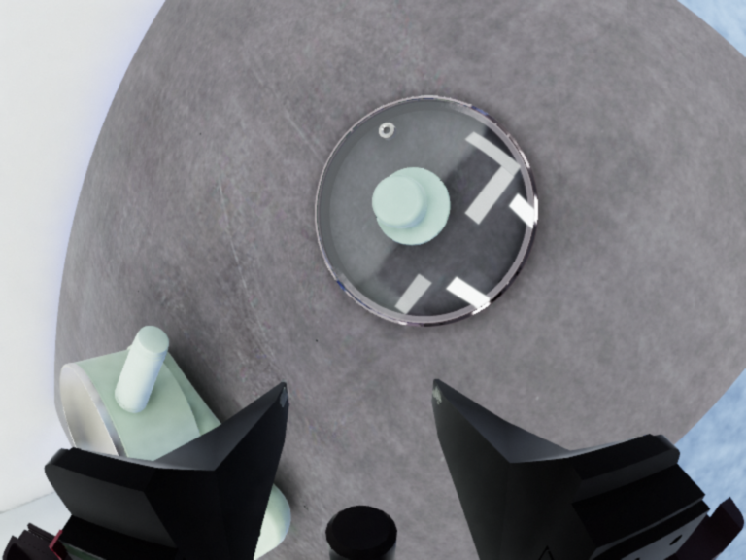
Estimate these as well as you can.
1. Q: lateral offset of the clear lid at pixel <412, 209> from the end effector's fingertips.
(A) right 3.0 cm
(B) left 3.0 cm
(A)
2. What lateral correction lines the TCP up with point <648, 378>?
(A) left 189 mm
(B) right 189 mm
(B)
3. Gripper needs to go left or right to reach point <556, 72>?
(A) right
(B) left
(A)
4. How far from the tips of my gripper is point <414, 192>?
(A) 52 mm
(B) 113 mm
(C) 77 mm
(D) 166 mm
(B)
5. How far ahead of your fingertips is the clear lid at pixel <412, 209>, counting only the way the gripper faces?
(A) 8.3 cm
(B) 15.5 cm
(A)
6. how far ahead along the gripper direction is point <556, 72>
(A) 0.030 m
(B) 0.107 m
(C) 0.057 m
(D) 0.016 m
(B)
